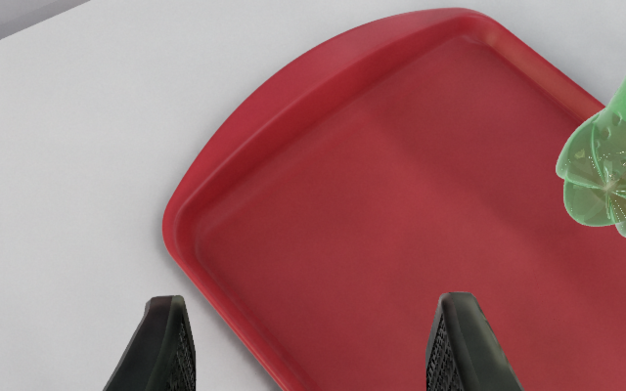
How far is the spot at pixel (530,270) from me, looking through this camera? 332 millimeters
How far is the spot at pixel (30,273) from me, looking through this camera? 311 millimeters
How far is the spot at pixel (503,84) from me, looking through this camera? 393 millimeters
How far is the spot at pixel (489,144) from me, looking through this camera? 369 millimeters
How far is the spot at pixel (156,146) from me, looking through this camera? 352 millimeters
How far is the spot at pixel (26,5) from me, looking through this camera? 411 millimeters
